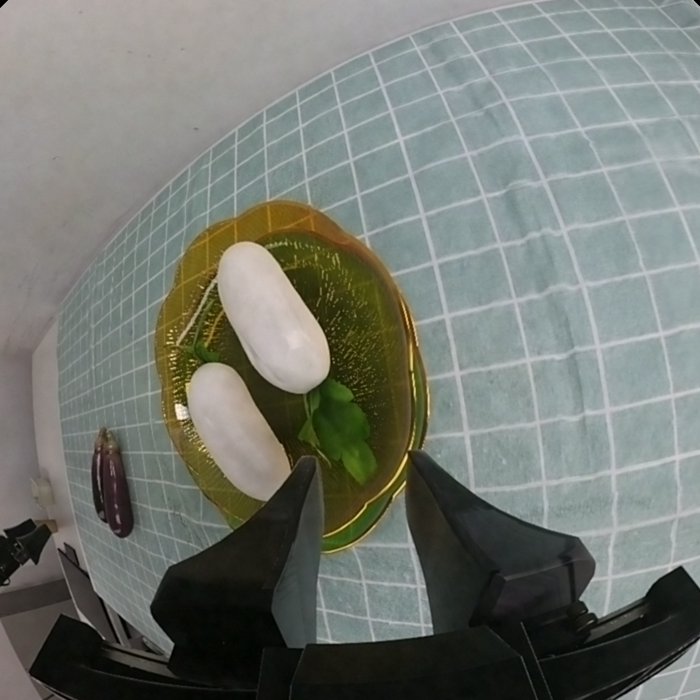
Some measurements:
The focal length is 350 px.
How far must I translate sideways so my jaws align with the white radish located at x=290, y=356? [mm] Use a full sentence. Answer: The TCP must translate sideways to align with the white radish located at x=290, y=356, by 37 mm to the left.
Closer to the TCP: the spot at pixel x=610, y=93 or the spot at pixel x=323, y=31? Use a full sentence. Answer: Between the spot at pixel x=610, y=93 and the spot at pixel x=323, y=31, my fingertips are closest to the spot at pixel x=610, y=93.
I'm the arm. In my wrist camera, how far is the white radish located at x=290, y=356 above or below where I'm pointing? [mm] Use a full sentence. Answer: Looking through the wrist camera, the vertical separation between the gripper's forward line and the white radish located at x=290, y=356 is 11 mm up.
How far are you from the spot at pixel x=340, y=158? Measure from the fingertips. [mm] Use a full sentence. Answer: Right now, the spot at pixel x=340, y=158 is 271 mm from the gripper tips.
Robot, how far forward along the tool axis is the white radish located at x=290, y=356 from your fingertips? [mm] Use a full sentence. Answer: Projected onto the approach axis, the distance from the fingertips to the white radish located at x=290, y=356 comes to 100 mm.
